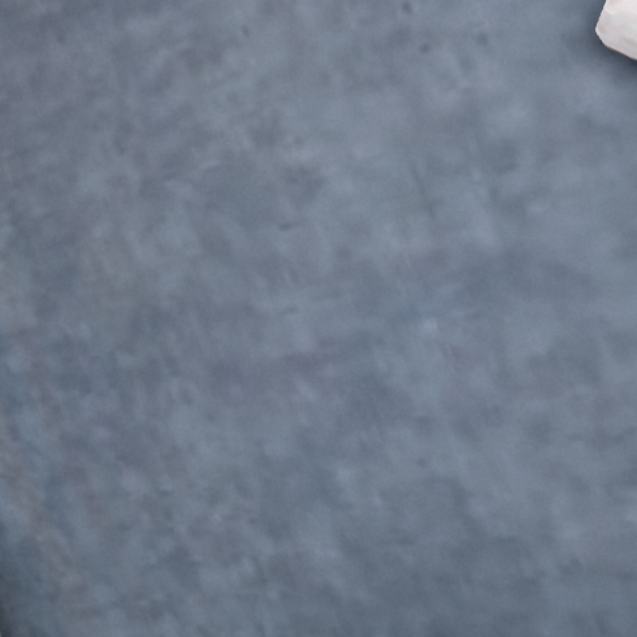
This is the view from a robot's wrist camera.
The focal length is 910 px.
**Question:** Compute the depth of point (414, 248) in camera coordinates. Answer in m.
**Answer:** 0.252 m

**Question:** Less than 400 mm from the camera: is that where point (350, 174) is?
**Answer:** Yep

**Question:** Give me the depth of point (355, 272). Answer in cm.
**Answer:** 25.8 cm

